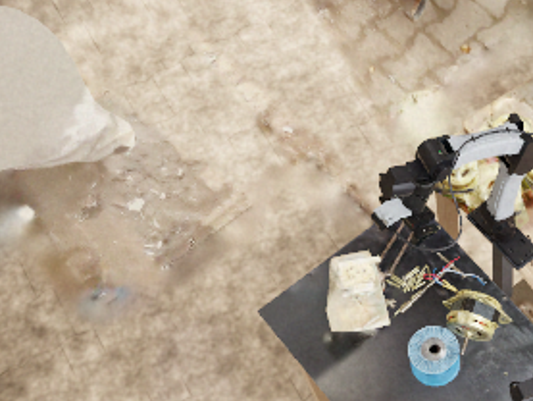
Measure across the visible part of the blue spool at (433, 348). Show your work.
True size ≈ 15.4 cm
Edge pixels: (433, 325), (433, 385)
Size in the image = 385 − 325 = 60 px
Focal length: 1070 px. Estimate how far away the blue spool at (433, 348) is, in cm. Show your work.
Depth = focal length × true size ÷ size in the image = 1070 × 15.4 ÷ 60 = 274.6 cm
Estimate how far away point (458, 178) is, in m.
3.08
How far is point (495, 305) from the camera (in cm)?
264.0
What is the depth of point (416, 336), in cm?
262.9
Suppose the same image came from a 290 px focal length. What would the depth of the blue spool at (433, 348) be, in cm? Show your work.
Depth = focal length × true size ÷ size in the image = 290 × 15.4 ÷ 60 = 74.4 cm
